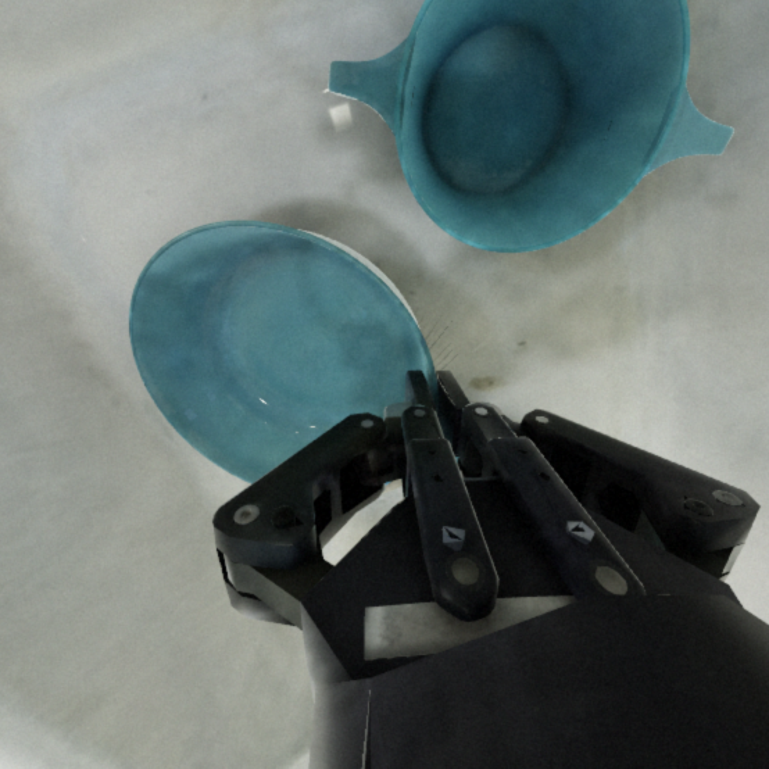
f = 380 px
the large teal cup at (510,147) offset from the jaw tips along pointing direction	6 cm
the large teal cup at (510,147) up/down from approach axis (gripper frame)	Up: 11 cm
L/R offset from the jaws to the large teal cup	Right: 5 cm
